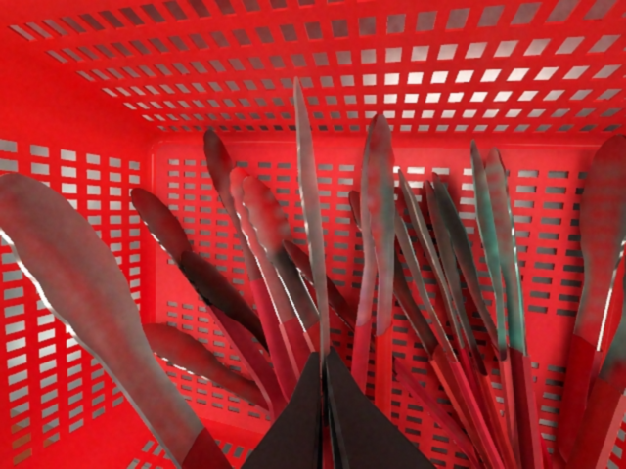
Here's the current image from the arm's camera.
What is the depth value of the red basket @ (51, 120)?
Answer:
The red basket @ (51, 120) sits about 18.3 centimeters away.
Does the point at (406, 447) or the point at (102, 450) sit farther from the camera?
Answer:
The farther one is the point at (102, 450).
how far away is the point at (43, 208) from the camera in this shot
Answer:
Around 10.5 centimeters.
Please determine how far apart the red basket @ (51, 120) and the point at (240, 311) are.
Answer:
Best guess: 18.0 centimeters.
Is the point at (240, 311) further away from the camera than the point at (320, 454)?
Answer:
yes
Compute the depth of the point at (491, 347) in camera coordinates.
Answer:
It's 19.3 centimeters away.
